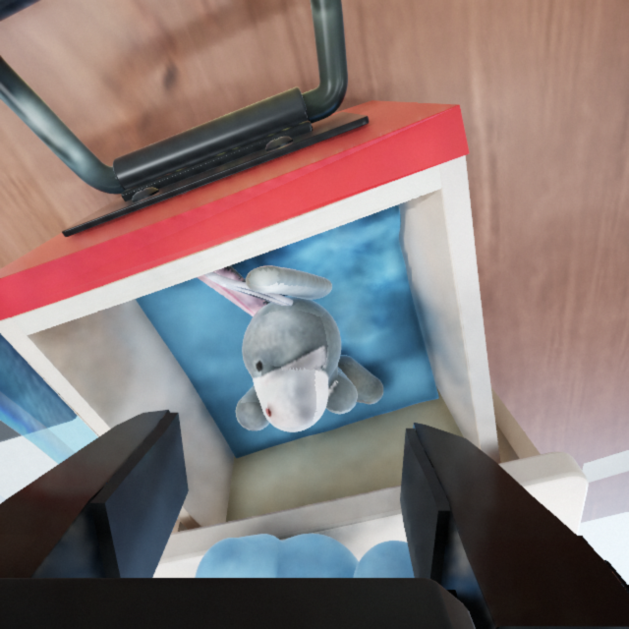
Query: For this image, determine the depth of the grey plush toy seen at x=300, y=359. Use centimeters.
Result: About 10.6 cm
Query: Quick one: depth of the spot at x=371, y=331? Use centimeters.
Result: About 15.0 cm
Query: Please tell me the depth of the spot at x=119, y=135 as seen from the camera. Use centimeters.
Result: About 14.3 cm
Query: How far is the spot at x=303, y=51 from me, looking through this camera? Use centimeters.
Result: About 13.4 cm
